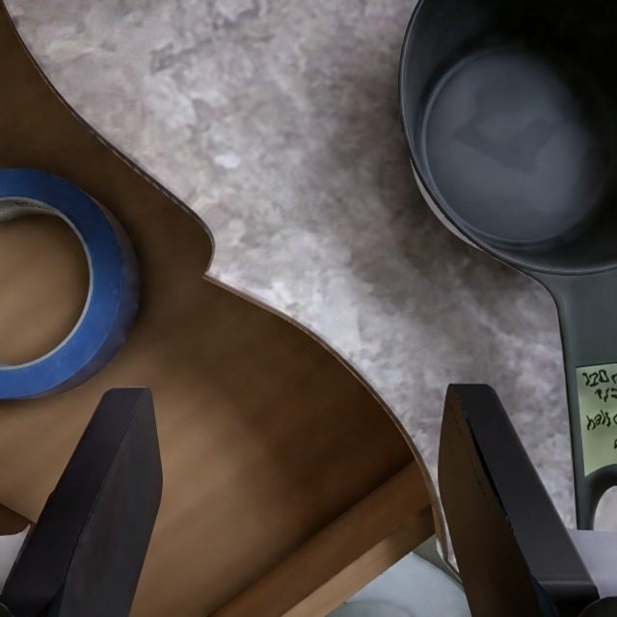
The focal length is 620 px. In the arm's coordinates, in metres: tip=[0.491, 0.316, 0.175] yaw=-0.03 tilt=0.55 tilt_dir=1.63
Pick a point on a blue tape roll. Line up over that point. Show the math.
Blue tape roll: at (91, 336)
Spot straight below the gripper: (327, 379)
Error right in the picture ≈ -0.107 m
Error up in the picture ≈ 0.020 m
Picture right, in the arm's axes = (cos(yaw), sin(yaw)) = (cos(-0.03), sin(-0.03)) = (1.000, -0.030)
Picture up, in the arm's axes = (-sin(yaw), cos(yaw)) = (0.030, 1.000)
Move = error right · picture right + error up · picture up = -0.107 · (1.000, -0.030) + 0.020 · (0.030, 1.000) = (-0.106, 0.023) m
Target = tip + move = (0.491, 0.316) + (-0.106, 0.023) = (0.385, 0.339) m
Length of the move = √((-0.106)² + 0.023²) = 0.108 m
Lined up before moving (within 0.02 m)? 0.108 ≥ 0.02, so no
